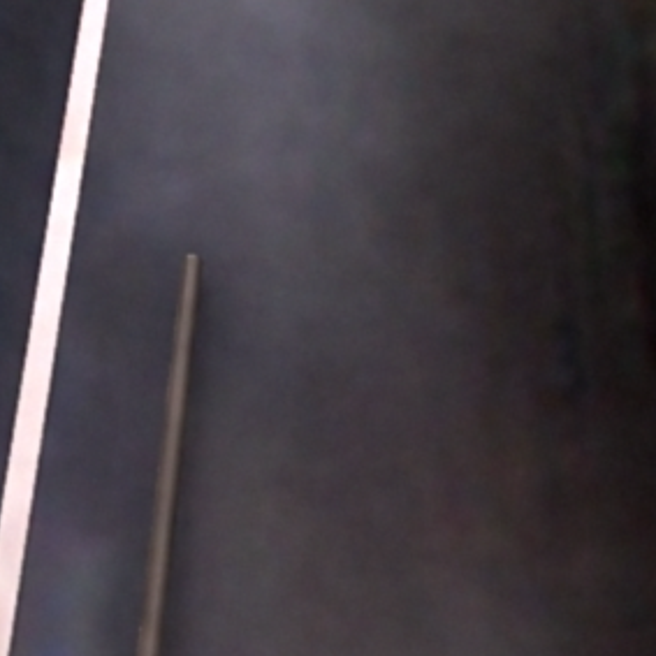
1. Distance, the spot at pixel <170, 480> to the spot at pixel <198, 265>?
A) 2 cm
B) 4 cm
B
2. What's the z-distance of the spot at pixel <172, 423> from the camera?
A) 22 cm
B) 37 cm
A
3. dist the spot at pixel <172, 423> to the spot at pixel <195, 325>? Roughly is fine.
2 cm
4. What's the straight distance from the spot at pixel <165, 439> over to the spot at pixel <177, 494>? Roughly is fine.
1 cm
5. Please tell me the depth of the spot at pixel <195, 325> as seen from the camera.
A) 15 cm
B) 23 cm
B
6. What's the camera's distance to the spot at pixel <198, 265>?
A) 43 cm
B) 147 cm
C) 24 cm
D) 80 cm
C
